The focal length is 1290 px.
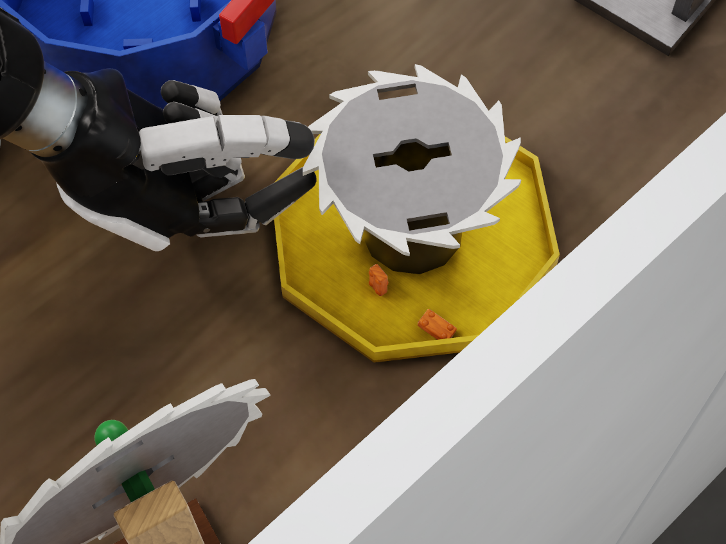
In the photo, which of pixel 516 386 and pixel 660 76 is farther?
pixel 660 76

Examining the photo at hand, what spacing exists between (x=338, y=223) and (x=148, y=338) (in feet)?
0.466

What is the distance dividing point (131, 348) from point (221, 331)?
56 millimetres

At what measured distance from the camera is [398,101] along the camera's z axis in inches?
30.69

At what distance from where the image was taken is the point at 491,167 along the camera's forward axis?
2.487 feet

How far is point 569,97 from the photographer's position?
34.73 inches

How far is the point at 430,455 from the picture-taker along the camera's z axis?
1.006 feet

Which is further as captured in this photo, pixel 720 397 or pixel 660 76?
pixel 660 76

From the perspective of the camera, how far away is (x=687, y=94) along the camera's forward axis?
88.3cm

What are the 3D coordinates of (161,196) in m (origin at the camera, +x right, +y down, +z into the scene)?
(-0.116, -0.044, 0.738)

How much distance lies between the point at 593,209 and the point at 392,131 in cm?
15.8

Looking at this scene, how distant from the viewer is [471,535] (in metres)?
0.426

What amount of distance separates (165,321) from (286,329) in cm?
7.6

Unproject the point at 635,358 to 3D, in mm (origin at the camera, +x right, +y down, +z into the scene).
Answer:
(90, 28, 423)

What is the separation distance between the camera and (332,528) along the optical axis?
299 mm

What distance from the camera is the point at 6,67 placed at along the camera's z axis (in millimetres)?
630

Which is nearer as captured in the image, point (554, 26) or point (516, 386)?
point (516, 386)
